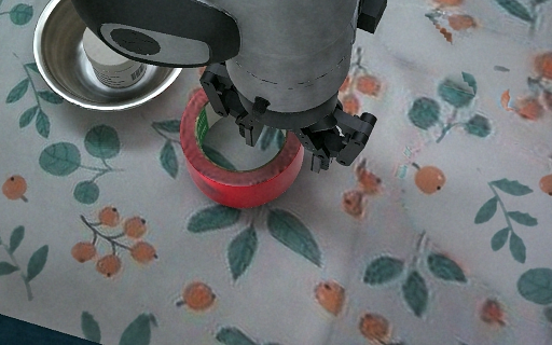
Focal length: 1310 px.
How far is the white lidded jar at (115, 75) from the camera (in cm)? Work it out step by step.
Actual size ≈ 4.1 cm
Edges: (97, 77), (144, 74)
Size in pixels = √((144 - 97)² + (77 - 74)²) = 47 px
Depth = focal length × actual size / size in pixels = 1310 × 4.1 / 47 = 114.3 cm
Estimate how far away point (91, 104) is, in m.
1.096
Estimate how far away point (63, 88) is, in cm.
110.2
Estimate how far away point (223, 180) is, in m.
1.066
